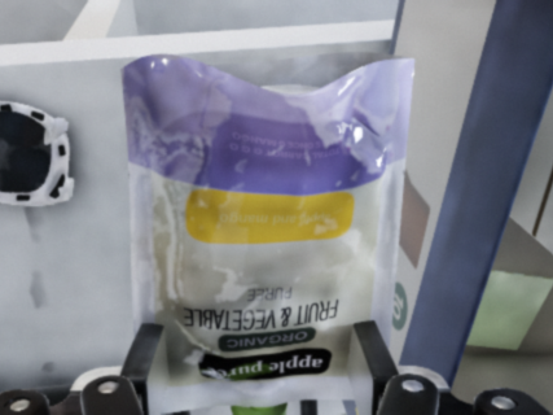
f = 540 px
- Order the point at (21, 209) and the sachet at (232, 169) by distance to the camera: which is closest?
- the sachet at (232, 169)
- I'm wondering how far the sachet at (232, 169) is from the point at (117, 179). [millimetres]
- 143 mm
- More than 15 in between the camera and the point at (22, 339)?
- no
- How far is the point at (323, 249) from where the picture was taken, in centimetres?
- 14.8 cm
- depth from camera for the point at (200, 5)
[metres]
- 0.408 m
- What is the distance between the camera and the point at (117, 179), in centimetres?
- 25.7 cm
